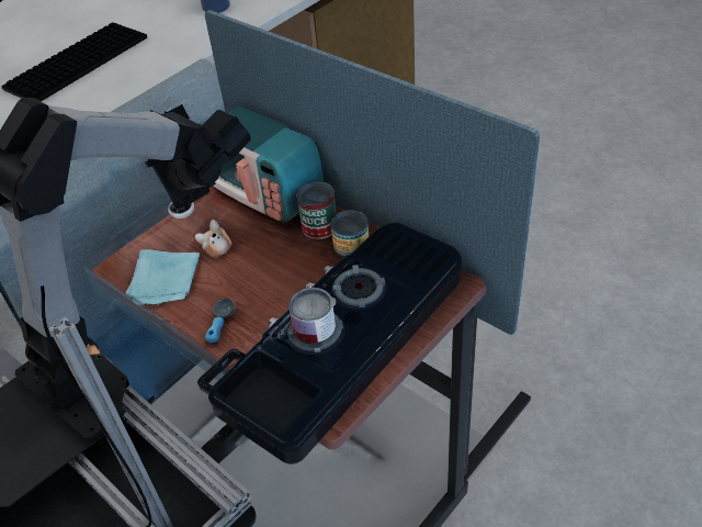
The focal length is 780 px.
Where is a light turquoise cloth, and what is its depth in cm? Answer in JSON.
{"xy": [154, 271], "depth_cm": 135.8}
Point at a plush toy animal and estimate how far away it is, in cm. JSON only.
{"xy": [213, 239], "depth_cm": 137.8}
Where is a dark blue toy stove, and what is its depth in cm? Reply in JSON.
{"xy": [265, 401], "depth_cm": 114.4}
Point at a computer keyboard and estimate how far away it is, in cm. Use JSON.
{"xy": [101, 48], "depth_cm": 195.6}
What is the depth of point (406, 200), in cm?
133.4
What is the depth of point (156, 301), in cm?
131.3
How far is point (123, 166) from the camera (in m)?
1.495
